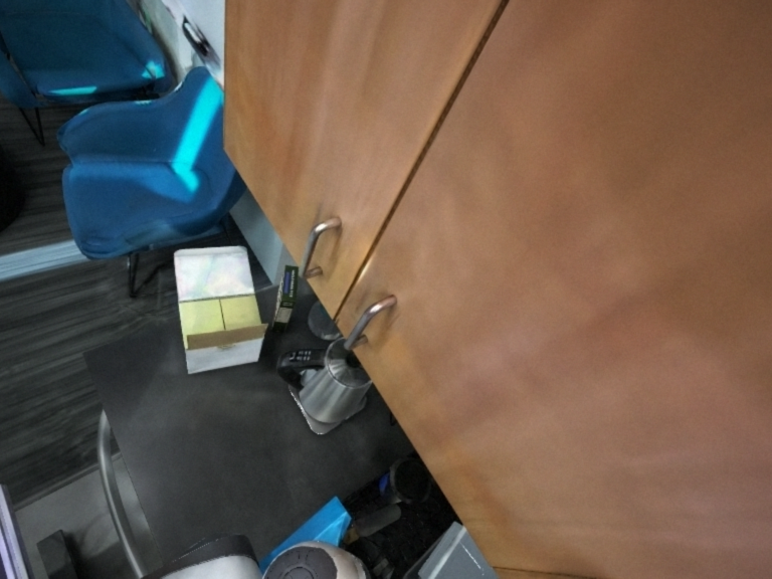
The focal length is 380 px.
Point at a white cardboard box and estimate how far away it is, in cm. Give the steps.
Pixel: (222, 301)
Edge pixels: (213, 247), (230, 365)
Apparent size = √((230 − 213)² + (365 − 247)²) = 119 px
Physical size ≈ 28.3 cm
Distance from the camera = focal length × physical size ÷ apparent size = 380 × 28.3 ÷ 119 = 90.4 cm
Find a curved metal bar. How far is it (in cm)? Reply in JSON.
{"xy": [129, 543], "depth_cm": 75.6}
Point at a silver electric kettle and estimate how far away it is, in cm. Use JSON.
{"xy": [342, 385], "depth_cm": 75.7}
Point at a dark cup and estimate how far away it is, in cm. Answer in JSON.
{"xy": [406, 470], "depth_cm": 77.2}
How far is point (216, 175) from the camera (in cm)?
178.1
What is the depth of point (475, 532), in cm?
42.4
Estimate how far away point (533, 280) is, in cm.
25.5
